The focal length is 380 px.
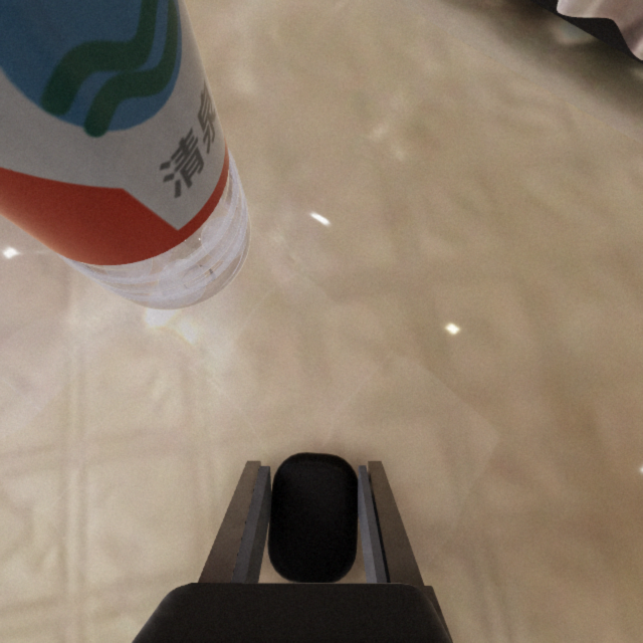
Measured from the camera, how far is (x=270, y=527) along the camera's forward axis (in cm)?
11.1

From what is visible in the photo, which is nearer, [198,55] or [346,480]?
[198,55]

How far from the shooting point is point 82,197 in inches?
2.94

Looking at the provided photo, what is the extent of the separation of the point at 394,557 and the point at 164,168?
0.316 ft

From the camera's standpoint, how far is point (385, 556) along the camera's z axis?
8.1 cm

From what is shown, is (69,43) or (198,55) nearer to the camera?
(69,43)

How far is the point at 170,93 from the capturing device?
7.1 centimetres

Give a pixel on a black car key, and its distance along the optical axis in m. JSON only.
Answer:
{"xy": [296, 542], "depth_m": 0.109}

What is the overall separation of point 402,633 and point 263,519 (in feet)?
0.265

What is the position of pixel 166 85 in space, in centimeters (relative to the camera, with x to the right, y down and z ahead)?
(-2.9, -4.4, 7.0)

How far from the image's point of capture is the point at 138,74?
63 millimetres

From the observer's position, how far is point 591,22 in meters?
0.695

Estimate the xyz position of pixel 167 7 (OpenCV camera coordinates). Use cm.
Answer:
(-2.6, -5.3, 6.4)

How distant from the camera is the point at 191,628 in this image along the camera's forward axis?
1.05 inches

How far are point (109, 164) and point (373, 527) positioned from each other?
95 millimetres

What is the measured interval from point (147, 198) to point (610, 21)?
96.2 centimetres

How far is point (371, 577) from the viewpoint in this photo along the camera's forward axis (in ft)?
0.271

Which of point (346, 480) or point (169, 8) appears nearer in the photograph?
point (169, 8)
